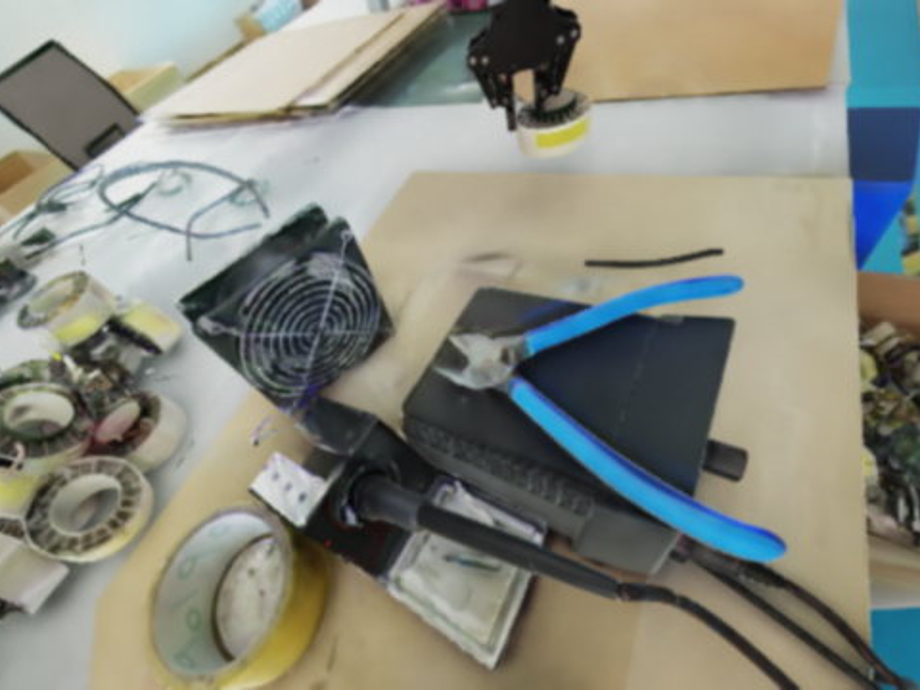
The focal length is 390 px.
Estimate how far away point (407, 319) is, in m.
0.36
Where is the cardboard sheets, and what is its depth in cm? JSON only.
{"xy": [296, 69], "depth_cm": 81.1}
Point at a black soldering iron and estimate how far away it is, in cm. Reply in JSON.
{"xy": [370, 493], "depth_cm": 20.3}
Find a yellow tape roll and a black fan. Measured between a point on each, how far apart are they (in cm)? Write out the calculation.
Yellow tape roll: at (181, 604), depth ~ 23.2 cm
Black fan: at (296, 347), depth ~ 29.9 cm
Offset across the image ~ 15.8 cm
Depth offset = 29.9 - 23.2 = 6.7 cm
Distance = sqrt(offset across the image**2 + depth offset**2) = sqrt(15.8**2 + 6.7**2) = 17.2 cm
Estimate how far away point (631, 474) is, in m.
0.15
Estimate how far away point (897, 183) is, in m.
0.66
